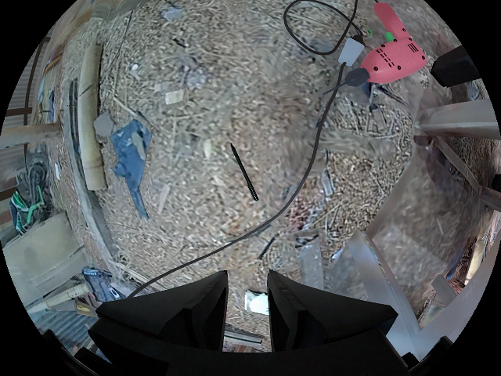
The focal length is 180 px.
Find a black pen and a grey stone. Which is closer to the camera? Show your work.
Black pen: at (249, 184), depth ~ 36.8 cm
Grey stone: at (106, 127), depth ~ 41.6 cm
Comparison: 36.8 < 41.6
Answer: black pen
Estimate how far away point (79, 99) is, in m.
0.347
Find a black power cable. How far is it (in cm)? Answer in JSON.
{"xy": [132, 294], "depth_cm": 18.8}
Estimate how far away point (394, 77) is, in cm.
19.7
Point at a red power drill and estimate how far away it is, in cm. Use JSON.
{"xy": [399, 55], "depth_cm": 16.8}
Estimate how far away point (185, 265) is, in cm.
31.6
